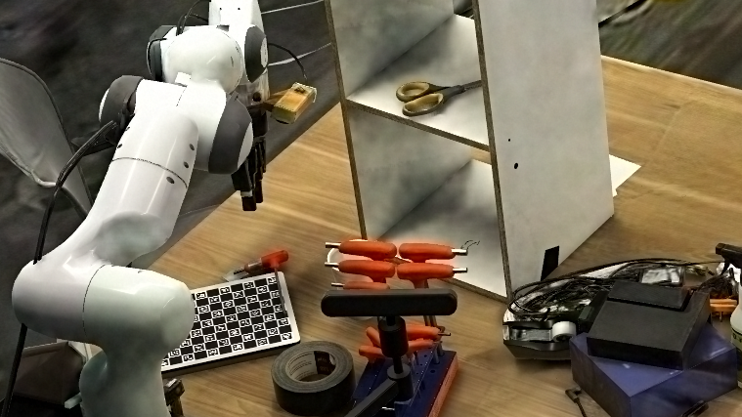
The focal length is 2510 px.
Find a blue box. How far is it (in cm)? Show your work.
Pixel: (650, 392)
Endpoints: (580, 387), (737, 373)
Size in pixels = √((737 − 580)² + (387 − 373)²) = 158 px
True size ≈ 24.3 cm
Depth = focal length × true size ÷ size in pixels = 2510 × 24.3 ÷ 158 = 386.0 cm
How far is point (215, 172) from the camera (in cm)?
354.5
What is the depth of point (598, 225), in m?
4.226
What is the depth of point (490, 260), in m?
4.152
